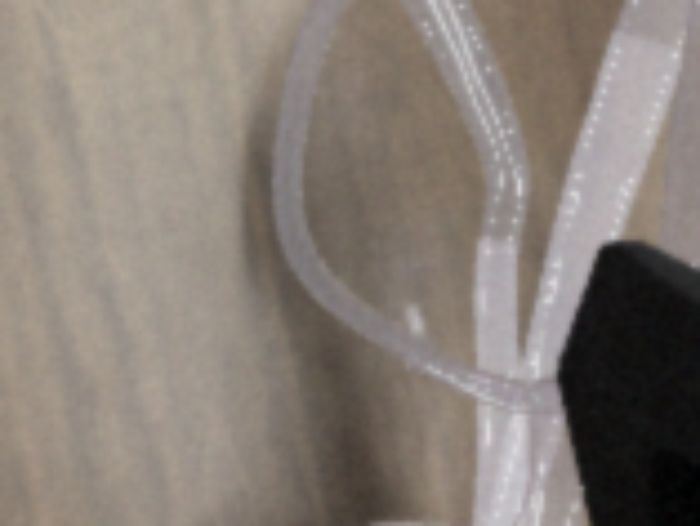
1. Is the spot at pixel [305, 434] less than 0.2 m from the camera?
Yes.
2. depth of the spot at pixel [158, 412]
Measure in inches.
6.0
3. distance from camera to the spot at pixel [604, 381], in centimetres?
9.9
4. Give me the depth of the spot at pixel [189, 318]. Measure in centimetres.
15.5
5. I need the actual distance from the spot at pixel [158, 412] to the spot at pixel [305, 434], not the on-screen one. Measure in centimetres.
1.8
